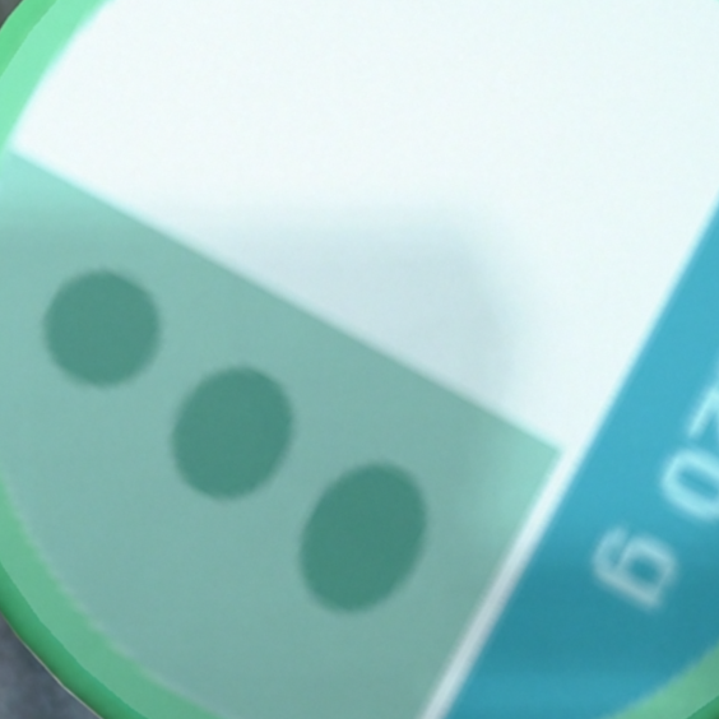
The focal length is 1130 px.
- Now determine: point column 45, row 691 or point column 525, row 114, which is farther from the camera?
= point column 45, row 691
- What's the depth of point column 23, row 363 in this frame? I need it in metres. Number only.
= 0.095
- Point column 255, row 389 is how far from the camera? I need it in metres. Number only.
= 0.096
- Give an estimate of the distance between point column 255, row 389 and point column 45, row 691. I need it in metres. Number only.
= 0.067
- Depth of point column 203, row 209 from the viewer? I need it in metres. Number only.
= 0.096
